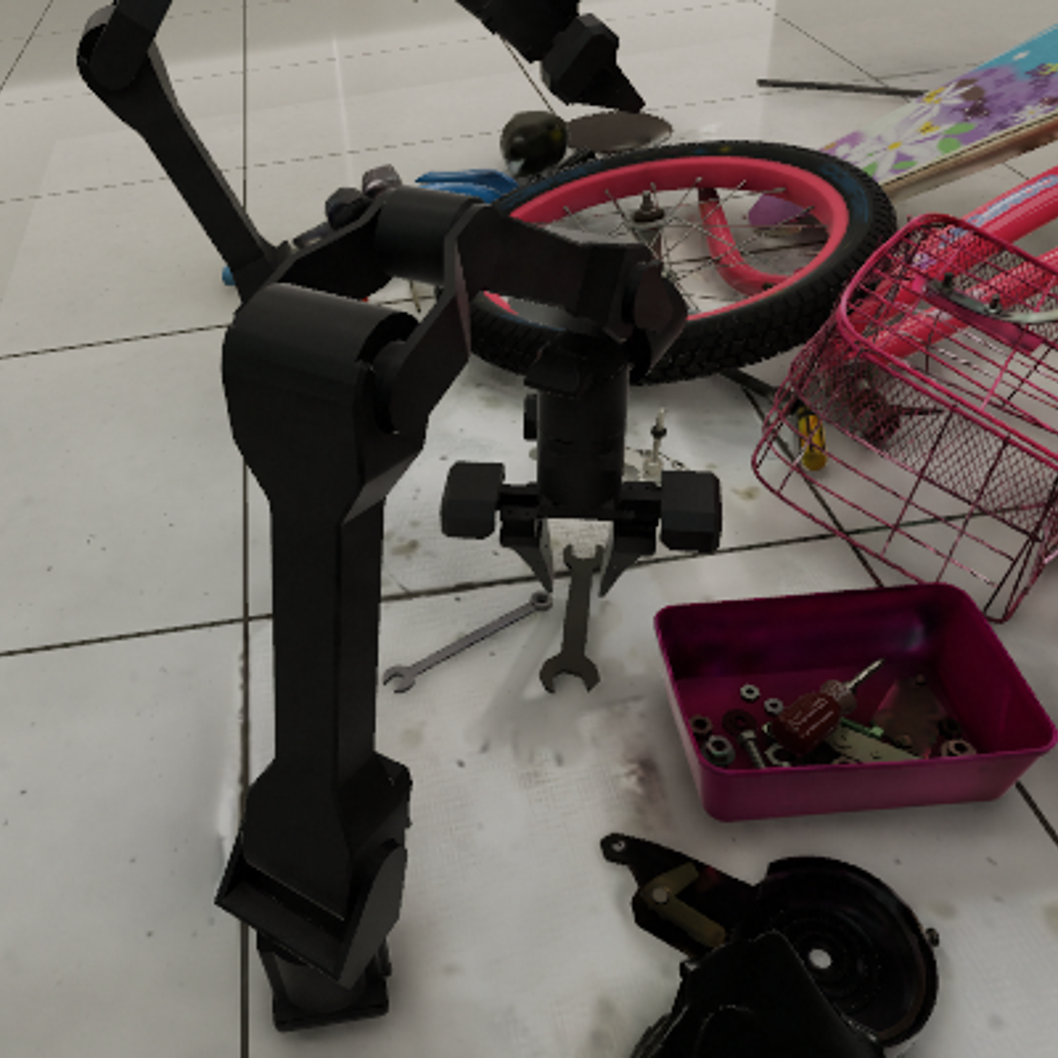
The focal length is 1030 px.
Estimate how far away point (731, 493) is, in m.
0.90
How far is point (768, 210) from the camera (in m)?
1.26
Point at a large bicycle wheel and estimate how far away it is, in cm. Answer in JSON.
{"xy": [845, 189], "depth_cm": 108.1}
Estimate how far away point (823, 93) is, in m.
1.58
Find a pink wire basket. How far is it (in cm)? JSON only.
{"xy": [1001, 331], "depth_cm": 76.0}
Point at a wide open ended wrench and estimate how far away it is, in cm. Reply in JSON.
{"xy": [575, 604], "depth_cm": 80.6}
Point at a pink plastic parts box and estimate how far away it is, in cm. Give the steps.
Pixel: (948, 620)
Edge pixels: (847, 589), (866, 811)
Size in pixels = sqrt((866 - 847)^2 + (811 - 589)^2) = 223 px
Physical size: about 14.9 cm
Distance from the camera = focal length * physical size / size in pixels = 1030 * 14.9 / 223 = 68.8 cm
